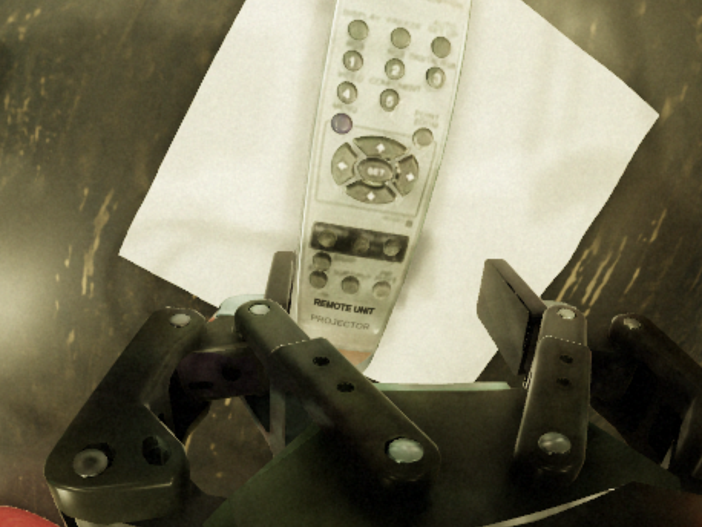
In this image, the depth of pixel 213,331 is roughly 11.8 centimetres.
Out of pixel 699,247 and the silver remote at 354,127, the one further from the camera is pixel 699,247.
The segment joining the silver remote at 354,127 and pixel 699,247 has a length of 18.8 centimetres.
